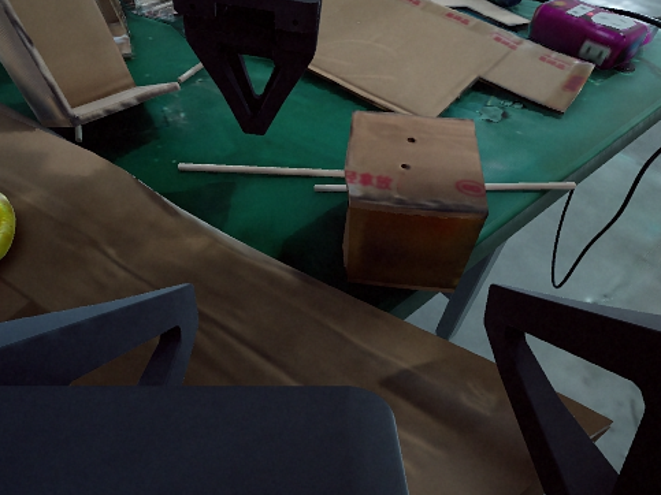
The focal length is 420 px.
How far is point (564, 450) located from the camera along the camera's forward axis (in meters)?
0.094

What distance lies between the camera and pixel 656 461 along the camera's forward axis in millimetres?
65

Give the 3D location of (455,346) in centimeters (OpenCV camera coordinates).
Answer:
(6.0, 4.8, 20.0)

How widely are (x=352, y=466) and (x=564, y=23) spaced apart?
528 mm

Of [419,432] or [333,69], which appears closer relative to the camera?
[419,432]

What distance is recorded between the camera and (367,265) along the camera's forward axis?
0.240 meters

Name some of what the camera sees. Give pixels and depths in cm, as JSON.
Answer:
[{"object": "small brown cardboard box", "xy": [424, 192], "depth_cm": 20.4}, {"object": "long wooden stick", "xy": [270, 170], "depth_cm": 31.4}]

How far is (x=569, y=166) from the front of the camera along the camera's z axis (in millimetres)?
333

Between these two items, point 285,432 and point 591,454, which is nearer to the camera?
point 285,432

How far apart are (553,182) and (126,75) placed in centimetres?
37.3

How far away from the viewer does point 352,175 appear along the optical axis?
0.211m

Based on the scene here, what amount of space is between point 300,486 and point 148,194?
22.9 cm

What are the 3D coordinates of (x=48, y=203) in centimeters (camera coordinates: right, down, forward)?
(-15.5, -2.4, 22.9)

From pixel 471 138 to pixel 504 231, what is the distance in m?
0.102

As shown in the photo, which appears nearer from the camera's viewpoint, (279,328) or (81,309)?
(81,309)

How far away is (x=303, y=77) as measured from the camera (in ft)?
1.350

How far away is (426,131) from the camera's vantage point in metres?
0.236

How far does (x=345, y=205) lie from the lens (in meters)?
0.299
